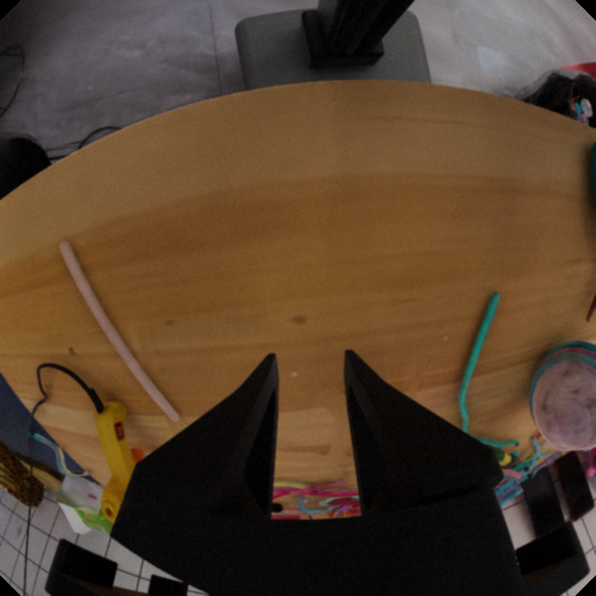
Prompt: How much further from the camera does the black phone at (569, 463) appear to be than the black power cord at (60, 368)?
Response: 157 mm.

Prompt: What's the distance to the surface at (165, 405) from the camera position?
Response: 192 mm.

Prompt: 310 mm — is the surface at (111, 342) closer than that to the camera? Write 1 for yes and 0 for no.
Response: 1

